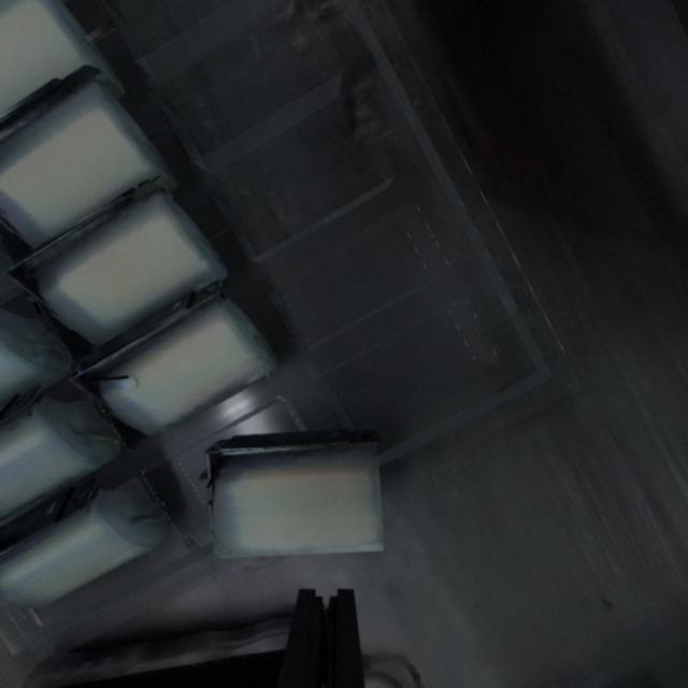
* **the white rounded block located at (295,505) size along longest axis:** 2.7 in
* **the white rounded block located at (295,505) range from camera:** 5.0 in
